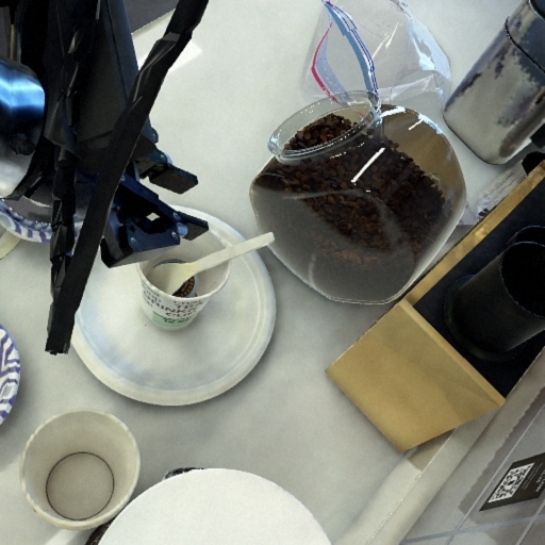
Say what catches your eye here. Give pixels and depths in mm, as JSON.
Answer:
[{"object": "spoon", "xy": [168, 284], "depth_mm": 694}, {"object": "wooden organizer", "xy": [414, 360], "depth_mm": 625}, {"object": "black canister", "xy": [508, 304], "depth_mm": 533}, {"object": "paper cup", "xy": [69, 456], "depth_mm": 633}]

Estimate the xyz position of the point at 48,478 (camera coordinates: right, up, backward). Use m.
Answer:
(-0.199, -0.183, -0.620)

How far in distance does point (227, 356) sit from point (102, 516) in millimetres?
254

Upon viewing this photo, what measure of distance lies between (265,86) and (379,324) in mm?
422

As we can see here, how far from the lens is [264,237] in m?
0.65

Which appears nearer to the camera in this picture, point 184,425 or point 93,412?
point 93,412

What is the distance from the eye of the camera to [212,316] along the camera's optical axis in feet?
2.50

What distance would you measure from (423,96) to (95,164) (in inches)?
27.60

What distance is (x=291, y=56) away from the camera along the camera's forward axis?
95.0cm

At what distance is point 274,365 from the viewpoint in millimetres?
757

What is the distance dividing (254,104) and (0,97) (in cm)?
54.6

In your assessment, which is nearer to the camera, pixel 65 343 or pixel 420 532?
pixel 65 343

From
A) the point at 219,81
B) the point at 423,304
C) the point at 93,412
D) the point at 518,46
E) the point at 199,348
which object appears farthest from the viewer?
the point at 219,81

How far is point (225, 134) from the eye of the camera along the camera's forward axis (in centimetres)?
86.9

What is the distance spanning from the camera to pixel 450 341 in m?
0.60

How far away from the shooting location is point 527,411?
607mm

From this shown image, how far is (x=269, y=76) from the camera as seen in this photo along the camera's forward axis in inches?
36.49

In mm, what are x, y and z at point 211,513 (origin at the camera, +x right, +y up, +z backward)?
(-32, -126, -364)
